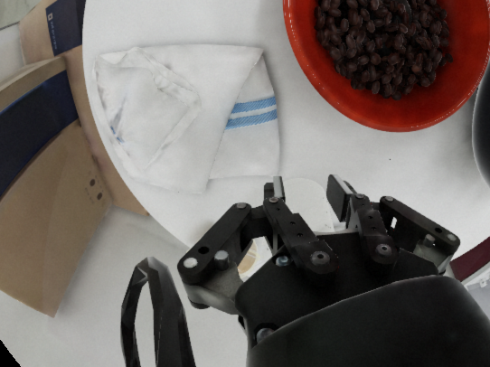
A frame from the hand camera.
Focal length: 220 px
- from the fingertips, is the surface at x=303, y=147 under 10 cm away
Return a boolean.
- True
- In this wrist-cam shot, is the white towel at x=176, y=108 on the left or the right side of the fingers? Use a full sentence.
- Aligning the TCP with the white towel at x=176, y=108 requires a shift to the left.
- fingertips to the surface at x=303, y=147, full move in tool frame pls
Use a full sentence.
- The hand-frame displacement from the fingertips to the surface at x=303, y=147 is 1.0 cm to the right, 1.4 cm up and 6.3 cm forward.
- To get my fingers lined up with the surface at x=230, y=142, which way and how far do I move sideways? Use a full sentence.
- The side offset from the fingertips to the surface at x=230, y=142 works out to 6.6 cm to the left.
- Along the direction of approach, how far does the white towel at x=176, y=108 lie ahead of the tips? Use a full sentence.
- The approach-axis offset between the TCP and the white towel at x=176, y=108 is 5.2 cm.
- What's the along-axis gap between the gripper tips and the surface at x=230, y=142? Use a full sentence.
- For the fingertips to be even with the surface at x=230, y=142, the arm must advance 6.3 cm.
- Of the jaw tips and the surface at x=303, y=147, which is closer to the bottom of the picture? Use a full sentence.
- The jaw tips are closer to the bottom edge than the surface at x=303, y=147.
